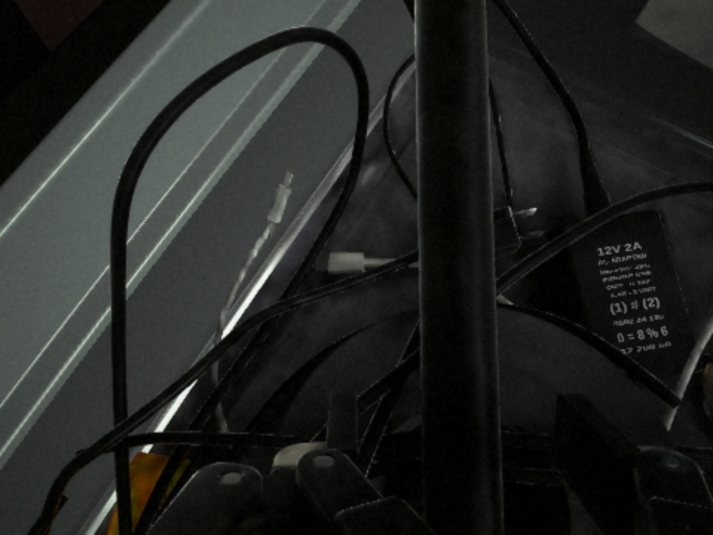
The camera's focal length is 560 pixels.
Is the black rod at (444, 222) in excess of 0.4m from the lens? -> Nope
So how much further back is the black cables at (623, 253) than the point at (531, 372), then in metres? Digits only. -> 0.062
Check which of the point at (703, 498) and the point at (621, 138) is farther from the camera. -> point at (621, 138)
How far from the camera would you say the point at (692, 161) is in metres? Digits only. -> 0.345
